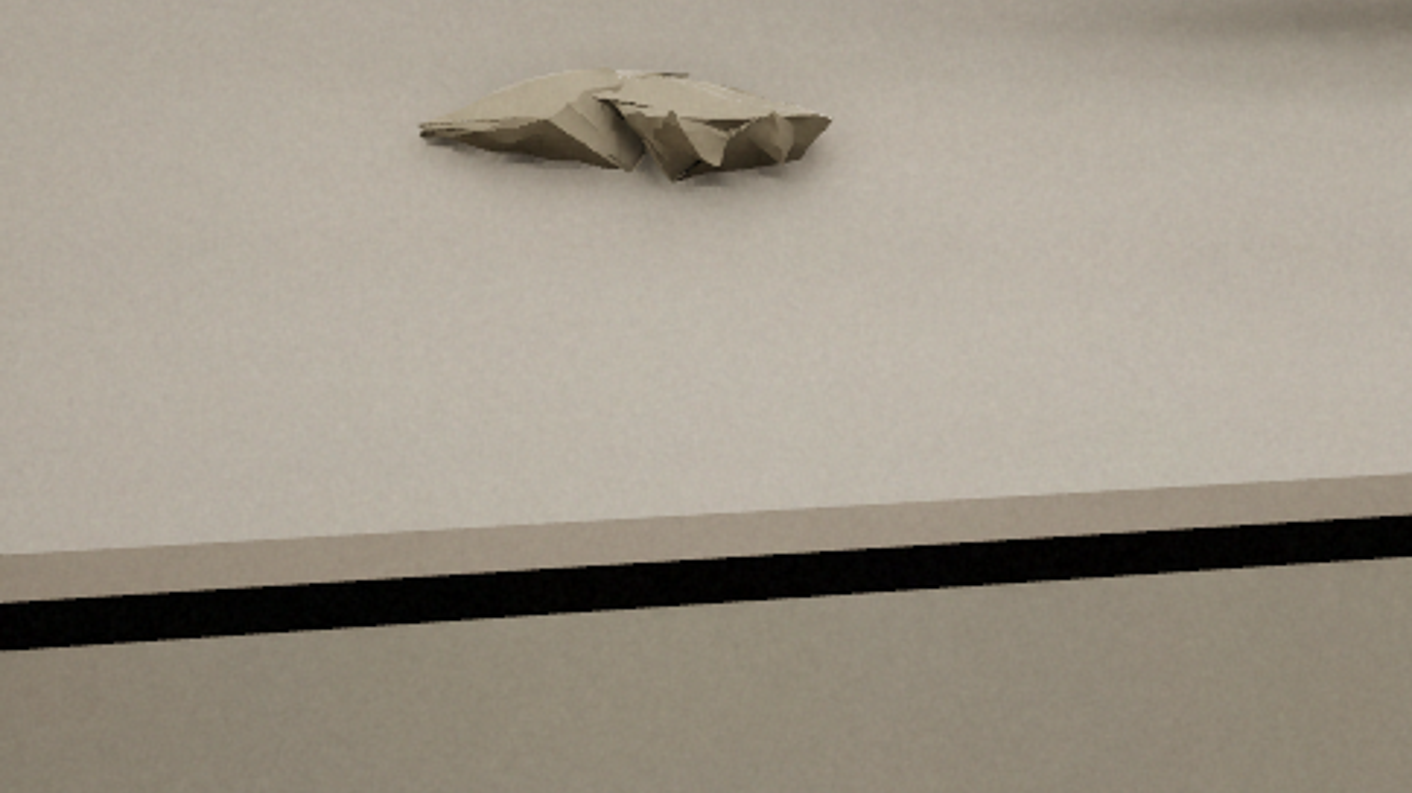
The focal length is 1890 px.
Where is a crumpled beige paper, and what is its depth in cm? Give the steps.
Pixel: (561, 129)
Edge pixels: (487, 95), (804, 149)
Size in the image = sqrt((804 - 487)**2 + (149 - 95)**2) = 322 px
Actual size ~ 5.9 cm
Depth = focal length * actual size / size in the image = 1890 * 5.9 / 322 = 34.6 cm
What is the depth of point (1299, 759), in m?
0.26
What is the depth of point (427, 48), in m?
0.37
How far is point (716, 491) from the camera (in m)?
0.29
